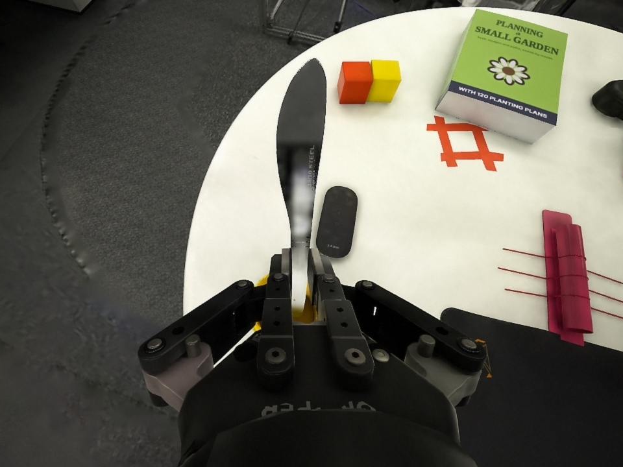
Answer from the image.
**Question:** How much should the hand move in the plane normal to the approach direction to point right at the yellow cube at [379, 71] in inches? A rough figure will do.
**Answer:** Right 6 inches, then up 7 inches.

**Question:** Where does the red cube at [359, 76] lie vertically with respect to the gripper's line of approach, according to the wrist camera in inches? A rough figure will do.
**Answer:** Up 7 inches.

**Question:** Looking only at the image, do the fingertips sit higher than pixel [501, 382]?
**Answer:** Yes.

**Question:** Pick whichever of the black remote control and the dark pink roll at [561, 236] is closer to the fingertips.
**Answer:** The black remote control.

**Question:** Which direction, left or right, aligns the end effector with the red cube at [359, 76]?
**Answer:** Right.

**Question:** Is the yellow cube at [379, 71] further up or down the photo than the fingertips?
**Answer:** Up.

